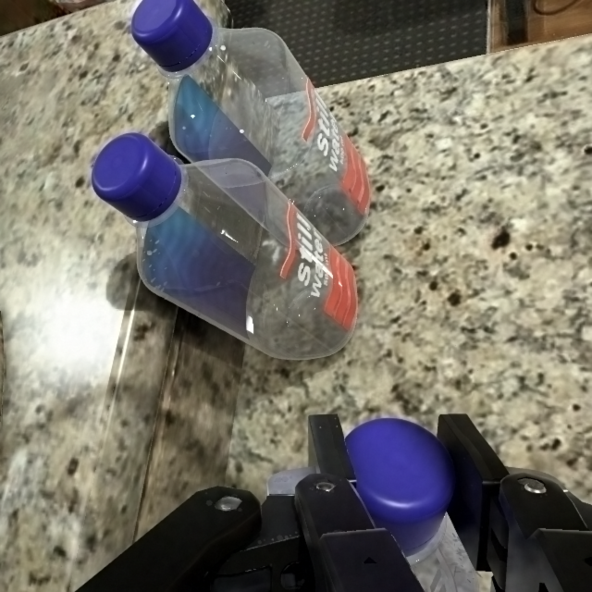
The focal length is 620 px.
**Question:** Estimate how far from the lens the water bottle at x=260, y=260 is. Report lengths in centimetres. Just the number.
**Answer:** 25.9

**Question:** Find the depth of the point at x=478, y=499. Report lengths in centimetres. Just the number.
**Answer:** 13.1

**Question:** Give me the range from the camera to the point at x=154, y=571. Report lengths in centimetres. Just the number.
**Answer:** 9.3

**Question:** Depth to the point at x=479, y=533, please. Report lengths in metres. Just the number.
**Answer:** 0.131

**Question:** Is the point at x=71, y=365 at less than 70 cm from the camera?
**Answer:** yes

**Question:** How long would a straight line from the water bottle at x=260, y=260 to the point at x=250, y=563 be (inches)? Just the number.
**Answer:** 6.4

